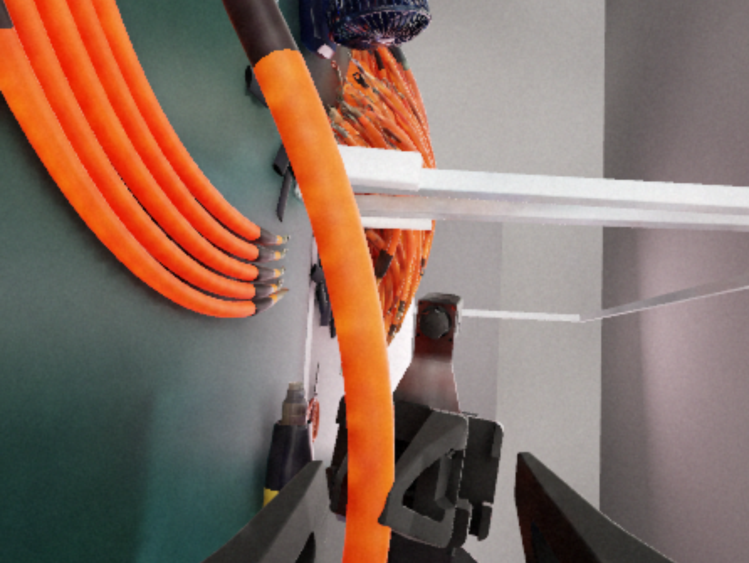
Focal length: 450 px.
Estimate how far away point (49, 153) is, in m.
0.261
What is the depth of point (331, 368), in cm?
98.1
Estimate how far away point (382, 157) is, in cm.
66.2
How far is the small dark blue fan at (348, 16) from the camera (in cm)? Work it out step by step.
Actual span ≈ 19.7 cm
Edges: (298, 25), (427, 4)
Span in pixels = sqrt((427 - 298)^2 + (25 - 4)^2) = 131 px
Depth = focal length * actual span / span in pixels = 450 * 19.7 / 131 = 67.7 cm
